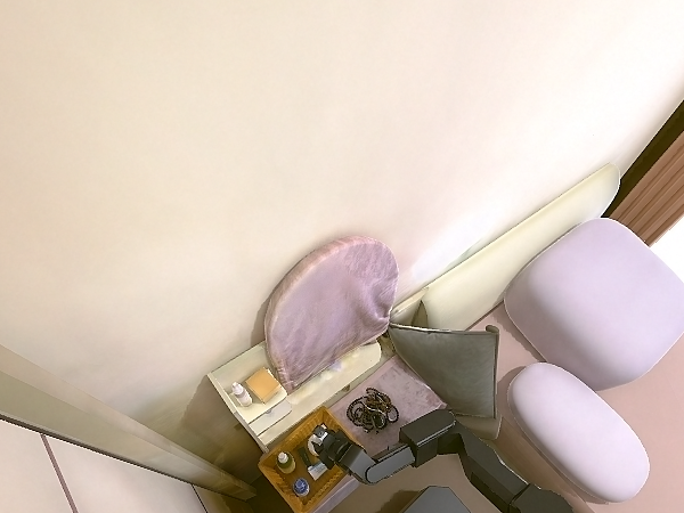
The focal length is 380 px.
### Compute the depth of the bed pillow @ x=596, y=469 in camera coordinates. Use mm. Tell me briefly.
About 1184 millimetres.

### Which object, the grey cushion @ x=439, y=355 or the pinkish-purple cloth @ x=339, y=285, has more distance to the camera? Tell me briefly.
Probably the grey cushion.

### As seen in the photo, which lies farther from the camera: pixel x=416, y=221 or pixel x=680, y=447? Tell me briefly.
Pixel x=680, y=447 lies farther out.

